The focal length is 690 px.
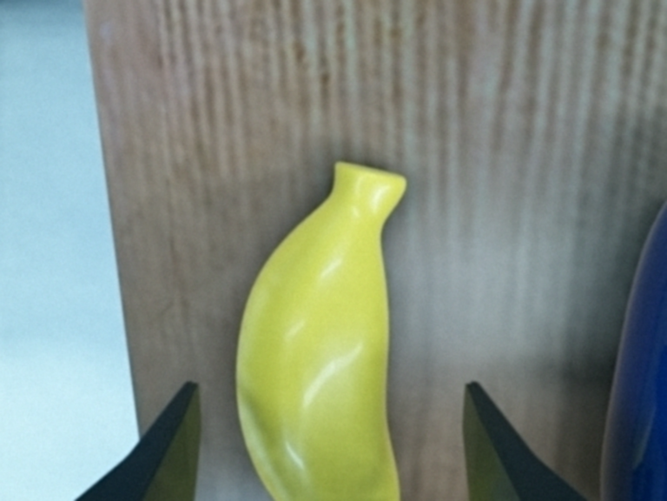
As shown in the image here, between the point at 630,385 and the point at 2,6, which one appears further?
the point at 2,6

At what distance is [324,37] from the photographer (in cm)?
15.2

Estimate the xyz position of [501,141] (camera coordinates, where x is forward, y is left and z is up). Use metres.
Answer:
(0.158, -0.039, 0.025)

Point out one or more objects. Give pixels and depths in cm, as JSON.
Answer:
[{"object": "yellow banana", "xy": [311, 366], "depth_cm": 13.9}]

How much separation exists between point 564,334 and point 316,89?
0.281 feet

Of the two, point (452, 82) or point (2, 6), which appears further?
point (2, 6)

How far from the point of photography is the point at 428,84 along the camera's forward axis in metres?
0.154

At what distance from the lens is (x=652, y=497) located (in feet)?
0.477

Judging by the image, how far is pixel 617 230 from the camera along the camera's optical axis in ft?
0.537

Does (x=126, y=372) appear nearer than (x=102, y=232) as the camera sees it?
No

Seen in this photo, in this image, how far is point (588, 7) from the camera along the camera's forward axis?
14.9 centimetres

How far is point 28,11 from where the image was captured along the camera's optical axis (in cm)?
85.9

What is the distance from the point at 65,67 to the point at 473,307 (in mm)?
840

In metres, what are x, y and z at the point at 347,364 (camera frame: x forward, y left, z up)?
(0.141, -0.003, -0.023)

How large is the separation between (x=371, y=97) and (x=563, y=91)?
0.043 metres

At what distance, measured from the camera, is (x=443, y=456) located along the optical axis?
7.18 inches

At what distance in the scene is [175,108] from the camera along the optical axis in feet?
0.514

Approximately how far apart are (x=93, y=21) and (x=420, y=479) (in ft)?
0.458
